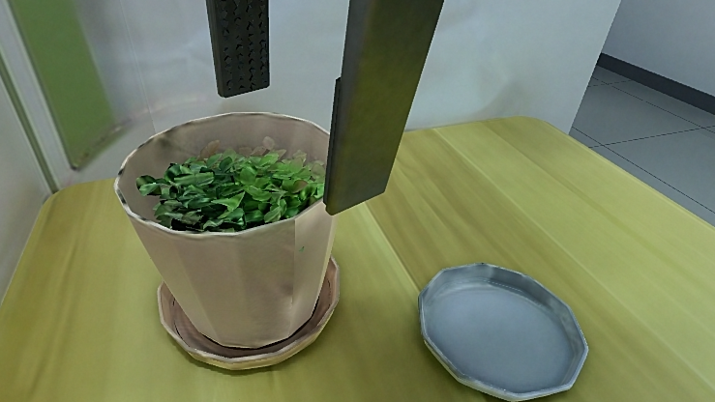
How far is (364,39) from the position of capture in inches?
3.97

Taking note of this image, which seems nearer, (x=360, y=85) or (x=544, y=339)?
(x=360, y=85)

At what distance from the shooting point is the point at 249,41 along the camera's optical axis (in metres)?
0.182

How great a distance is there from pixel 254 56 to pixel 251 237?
0.282ft

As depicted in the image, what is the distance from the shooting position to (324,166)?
11.60 inches

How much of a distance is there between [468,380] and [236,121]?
237 mm

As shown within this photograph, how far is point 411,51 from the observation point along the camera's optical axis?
11.4 cm

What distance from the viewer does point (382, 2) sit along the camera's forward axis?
0.096m

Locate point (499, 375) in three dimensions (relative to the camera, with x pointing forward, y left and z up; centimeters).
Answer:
(28.4, -9.3, -11.4)

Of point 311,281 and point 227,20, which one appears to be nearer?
point 227,20

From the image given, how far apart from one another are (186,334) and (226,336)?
4.6 centimetres

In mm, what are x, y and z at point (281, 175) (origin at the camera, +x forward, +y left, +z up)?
(265, 49, 17)

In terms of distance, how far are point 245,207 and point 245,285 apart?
0.045 m

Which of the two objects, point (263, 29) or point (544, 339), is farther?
point (544, 339)

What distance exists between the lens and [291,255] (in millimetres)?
224

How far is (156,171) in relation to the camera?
276mm

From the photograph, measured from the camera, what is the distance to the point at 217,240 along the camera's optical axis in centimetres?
19.8
